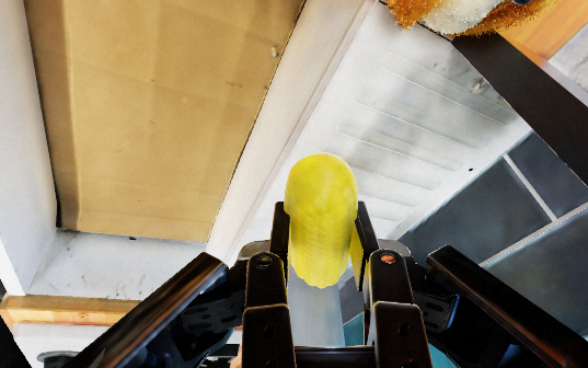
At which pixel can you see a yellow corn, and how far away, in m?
[326, 207], 0.110 m

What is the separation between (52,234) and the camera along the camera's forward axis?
12.29 inches

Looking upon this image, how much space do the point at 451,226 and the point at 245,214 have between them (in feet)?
0.464

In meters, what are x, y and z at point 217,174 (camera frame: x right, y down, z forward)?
(-0.075, -0.009, 0.305)

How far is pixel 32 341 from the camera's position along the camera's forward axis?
0.288 meters

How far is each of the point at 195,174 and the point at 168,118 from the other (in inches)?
2.66

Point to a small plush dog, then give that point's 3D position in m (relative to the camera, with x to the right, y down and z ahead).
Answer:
(467, 3), at (0.050, -0.052, 0.088)

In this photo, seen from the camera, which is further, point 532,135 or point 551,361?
point 532,135

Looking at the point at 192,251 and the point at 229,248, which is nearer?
the point at 229,248

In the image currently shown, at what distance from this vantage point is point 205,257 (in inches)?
3.76

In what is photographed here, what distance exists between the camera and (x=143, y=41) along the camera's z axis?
20.3 cm

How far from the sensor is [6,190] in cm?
20.7

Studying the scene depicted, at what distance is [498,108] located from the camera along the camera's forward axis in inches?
5.87

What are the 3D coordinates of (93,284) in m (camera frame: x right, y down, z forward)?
(-0.195, 0.098, 0.303)

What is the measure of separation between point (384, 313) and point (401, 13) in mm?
90

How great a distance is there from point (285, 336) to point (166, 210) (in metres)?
0.294

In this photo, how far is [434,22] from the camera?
97mm

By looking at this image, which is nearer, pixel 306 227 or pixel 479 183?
pixel 306 227

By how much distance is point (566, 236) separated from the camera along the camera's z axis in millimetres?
134
